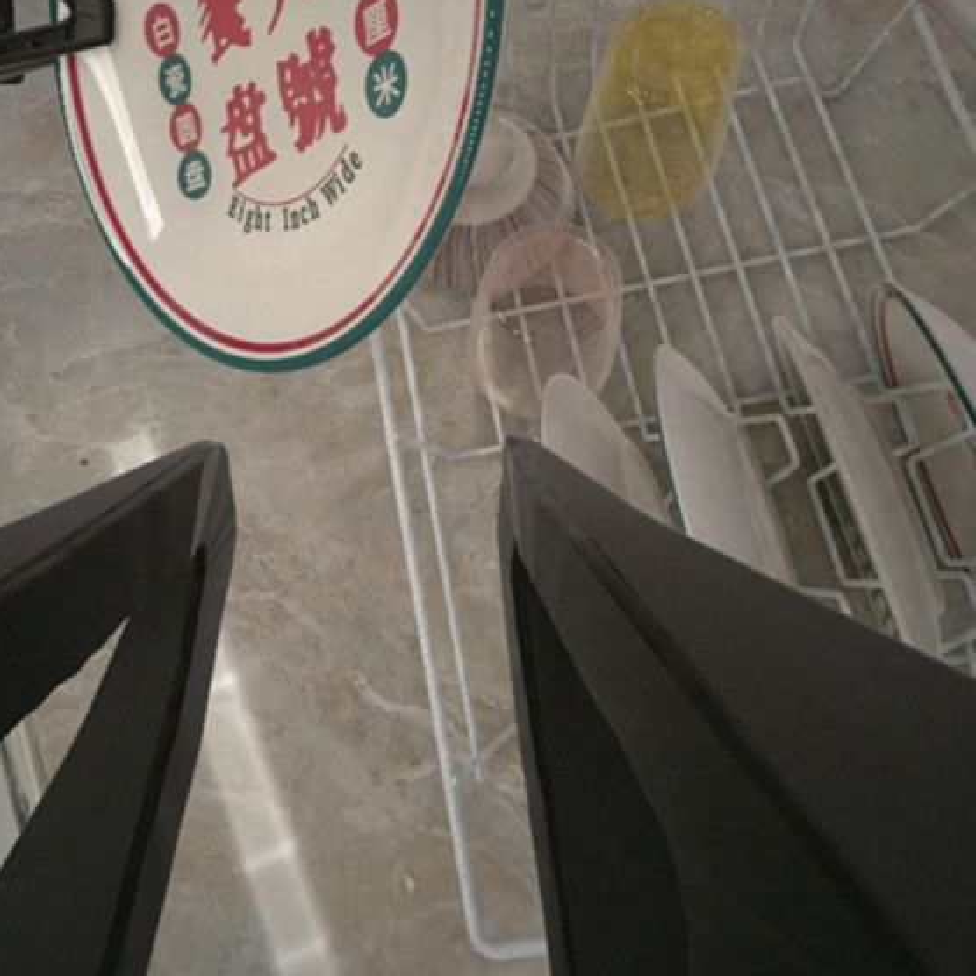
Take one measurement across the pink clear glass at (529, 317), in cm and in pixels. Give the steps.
Real size ≈ 7.1 cm
Opposite edges: (474, 306), (619, 335)
Size in the image = √((619 - 474)² + (335 - 306)²) = 148 px
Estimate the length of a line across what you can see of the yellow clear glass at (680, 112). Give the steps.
Real size ≈ 7.3 cm
Opposite edges: (592, 87), (728, 126)
Size in the image = √((728 - 592)² + (126 - 87)²) = 141 px
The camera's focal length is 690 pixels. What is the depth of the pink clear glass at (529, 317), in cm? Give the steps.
Distance = focal length · real size / size in the image = 690 · 7.1 / 148 = 33.1 cm
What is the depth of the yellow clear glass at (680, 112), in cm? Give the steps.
Distance = focal length · real size / size in the image = 690 · 7.3 / 141 = 35.7 cm
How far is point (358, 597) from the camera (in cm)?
41.0
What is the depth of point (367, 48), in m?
0.192
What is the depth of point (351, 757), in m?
0.389
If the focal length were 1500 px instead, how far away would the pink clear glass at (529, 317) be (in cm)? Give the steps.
Distance = focal length · real size / size in the image = 1500 · 7.1 / 148 = 72.0 cm
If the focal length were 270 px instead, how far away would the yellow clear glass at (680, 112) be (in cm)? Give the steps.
Distance = focal length · real size / size in the image = 270 · 7.3 / 141 = 14.0 cm
